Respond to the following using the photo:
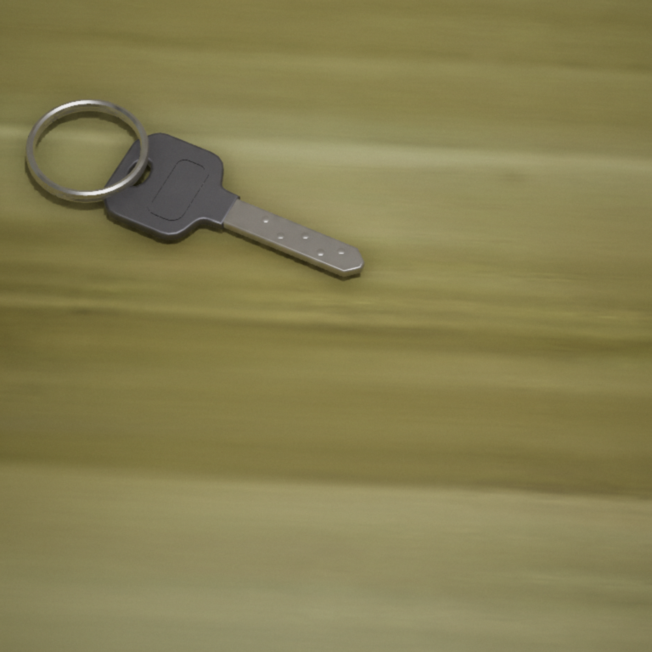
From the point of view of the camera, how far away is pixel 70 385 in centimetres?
43.5

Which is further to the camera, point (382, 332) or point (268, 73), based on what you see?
point (268, 73)

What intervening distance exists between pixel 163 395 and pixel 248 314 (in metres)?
0.03

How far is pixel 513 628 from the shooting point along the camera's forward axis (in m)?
0.41

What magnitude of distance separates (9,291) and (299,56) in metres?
0.10

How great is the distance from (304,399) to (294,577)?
42 mm

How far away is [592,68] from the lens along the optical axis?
48.8 centimetres

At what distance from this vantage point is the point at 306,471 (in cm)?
42.6

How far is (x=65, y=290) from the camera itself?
448 millimetres

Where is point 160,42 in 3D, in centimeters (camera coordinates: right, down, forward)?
(-4.0, -6.9, 48.7)

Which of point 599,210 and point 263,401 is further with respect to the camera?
point 599,210

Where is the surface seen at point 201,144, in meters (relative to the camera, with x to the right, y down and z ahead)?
(-0.029, -0.042, 0.471)

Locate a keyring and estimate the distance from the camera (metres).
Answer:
(188, 205), 0.457 metres

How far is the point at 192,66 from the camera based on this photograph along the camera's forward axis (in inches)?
19.03

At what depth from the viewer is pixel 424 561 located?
16.39 inches

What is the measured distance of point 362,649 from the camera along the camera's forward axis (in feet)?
1.33

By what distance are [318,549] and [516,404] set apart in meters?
0.06

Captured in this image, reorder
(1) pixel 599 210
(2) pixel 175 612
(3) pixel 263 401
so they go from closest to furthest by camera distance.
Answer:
(2) pixel 175 612
(3) pixel 263 401
(1) pixel 599 210
